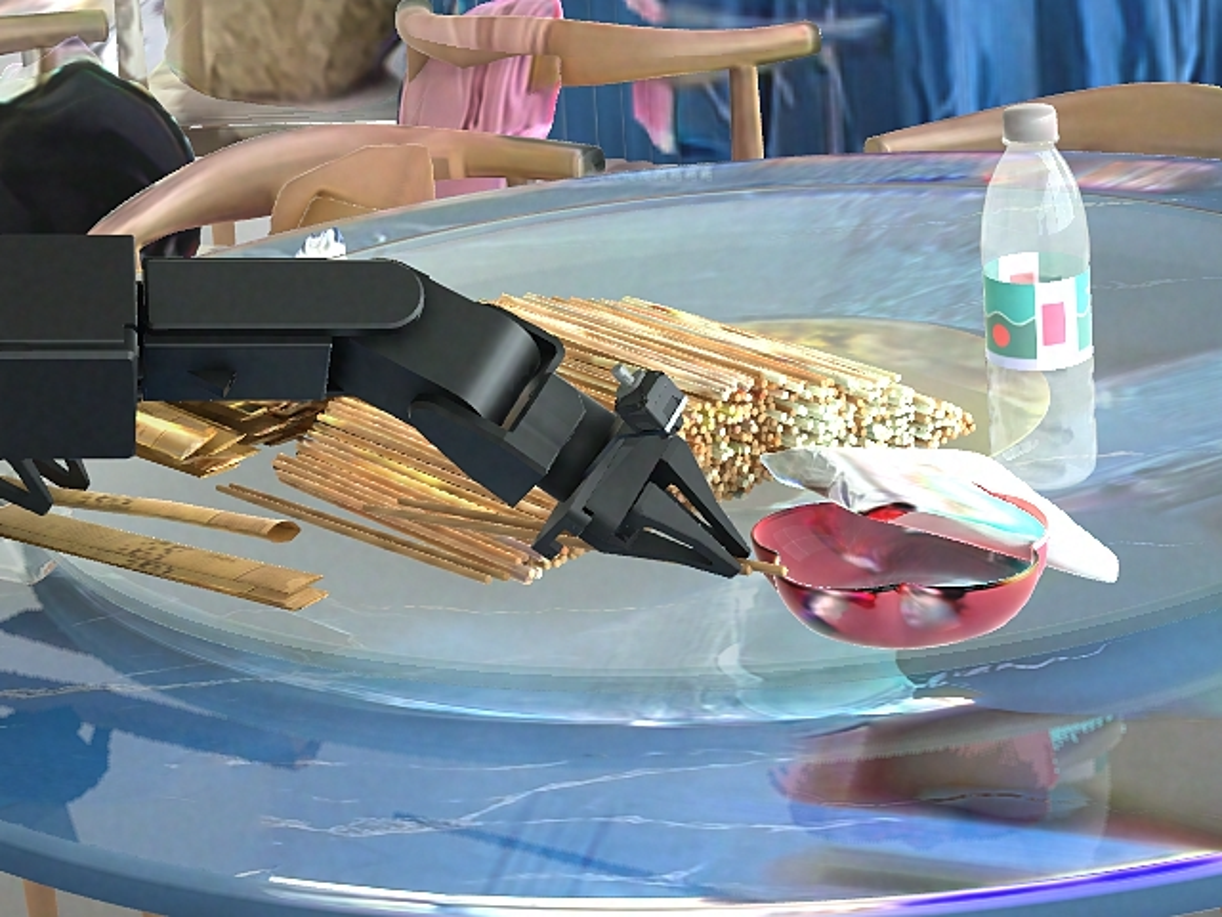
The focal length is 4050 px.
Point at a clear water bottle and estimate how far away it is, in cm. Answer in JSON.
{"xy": [1018, 220], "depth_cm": 245.7}
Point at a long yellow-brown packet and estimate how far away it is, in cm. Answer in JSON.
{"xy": [105, 499], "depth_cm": 248.9}
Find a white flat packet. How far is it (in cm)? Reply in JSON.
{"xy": [919, 491], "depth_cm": 233.5}
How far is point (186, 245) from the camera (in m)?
4.000
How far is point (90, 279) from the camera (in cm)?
215.9
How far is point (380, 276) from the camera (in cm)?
218.6
